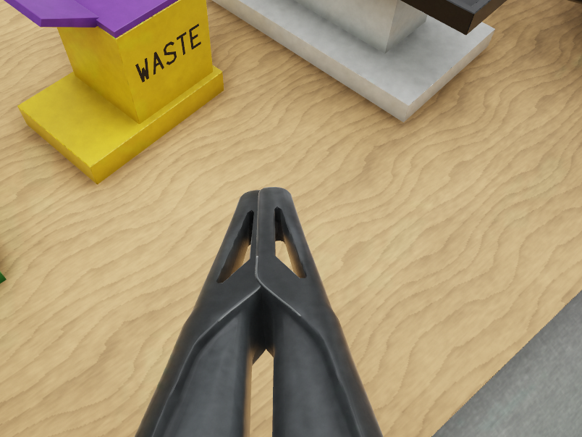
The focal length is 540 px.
Which of pixel [469, 227] or pixel [6, 409] is the shorter distance from the camera? Answer: pixel [6, 409]
Depth of the waste bin at [162, 62] from the viewer? Answer: 21.1 centimetres
Could you estimate how far pixel [294, 78] is from the camera? Answer: 25.8 centimetres
In terms of depth, which comes first from the camera: pixel [397, 221] or pixel [250, 259]? Answer: pixel [250, 259]
What's the depth to pixel [47, 69]? Answer: 25.5 centimetres
From the camera, how far is pixel [488, 383]? Answer: 22.7 centimetres
distance pixel [397, 221] and the waste bin at [162, 62] Answer: 11.3 centimetres
